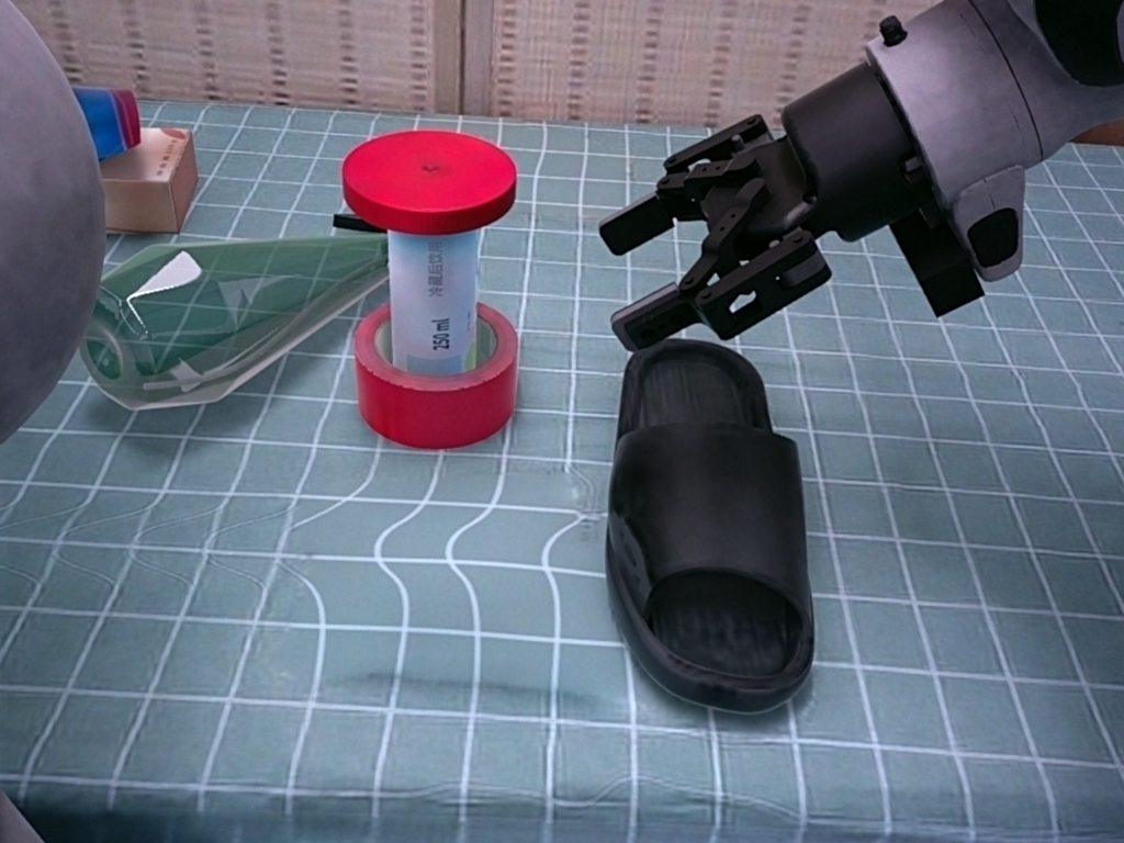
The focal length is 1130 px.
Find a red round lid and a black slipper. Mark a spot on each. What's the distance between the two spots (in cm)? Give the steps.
Red round lid: pixel (392, 181), depth ≈ 61.7 cm
Black slipper: pixel (700, 627), depth ≈ 58.1 cm
Gap in the image plane ≈ 28.7 cm
Depth gap = 61.7 − 58.1 = 3.6 cm
Straight-line distance = √(gap in the image plane² + depth gap²) = √(28.7² + 3.6²) = 28.9 cm
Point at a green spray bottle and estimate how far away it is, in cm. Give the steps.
Pixel: (218, 299)
Edges: (230, 240), (238, 386)
Apparent size = √((238 − 230)² + (386 − 240)²) = 146 px
Actual size ≈ 9.0 cm
Depth = focal length × actual size ÷ apparent size = 1130 × 9.0 ÷ 146 = 69.7 cm
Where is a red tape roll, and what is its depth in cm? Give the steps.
Pixel: (453, 422)
Edges: (355, 377), (516, 375)
Apparent size = √((516 − 355)² + (377 − 375)²) = 161 px
Actual size ≈ 9.8 cm
Depth = focal length × actual size ÷ apparent size = 1130 × 9.8 ÷ 161 = 68.8 cm
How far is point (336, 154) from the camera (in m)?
0.983
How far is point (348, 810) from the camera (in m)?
0.507
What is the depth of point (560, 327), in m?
0.803
